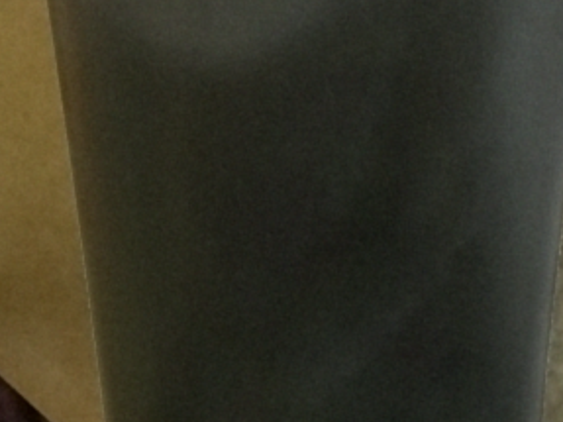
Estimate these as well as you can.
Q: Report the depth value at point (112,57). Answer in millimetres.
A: Point (112,57) is at a depth of 117 millimetres.
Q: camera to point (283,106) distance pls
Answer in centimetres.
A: The distance between the lens and point (283,106) is 11.5 centimetres.
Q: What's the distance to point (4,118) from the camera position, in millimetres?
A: Point (4,118) appears at a camera distance of 891 millimetres.
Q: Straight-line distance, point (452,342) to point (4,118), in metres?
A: distance from point (452,342) to point (4,118) is roughly 0.797 metres
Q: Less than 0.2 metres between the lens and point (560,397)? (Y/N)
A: Y
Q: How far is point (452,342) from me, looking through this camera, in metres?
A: From the lens, point (452,342) is about 0.124 metres away.
